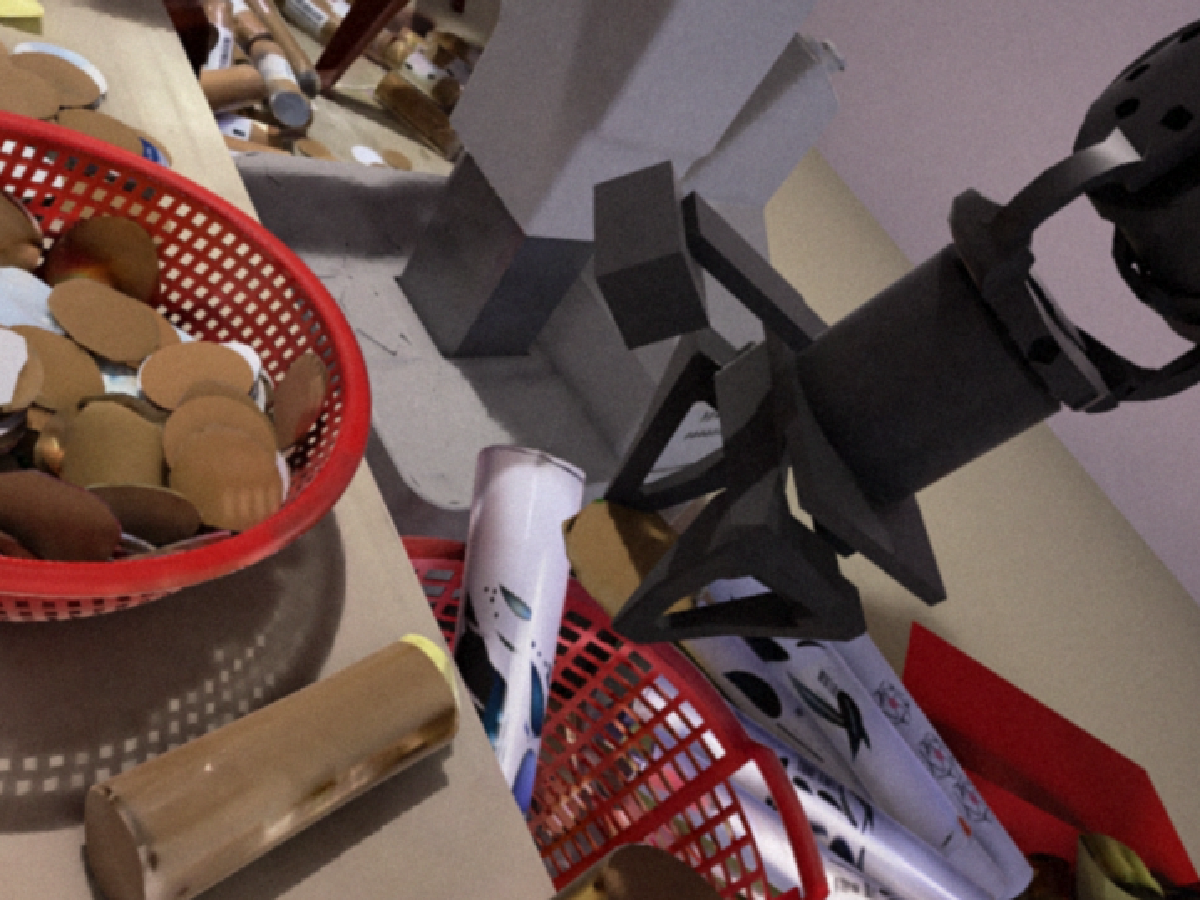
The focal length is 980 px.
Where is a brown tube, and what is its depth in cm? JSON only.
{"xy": [238, 770], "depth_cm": 40.7}
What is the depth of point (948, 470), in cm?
28.5
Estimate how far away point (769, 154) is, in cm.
109.4
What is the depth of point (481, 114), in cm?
92.8
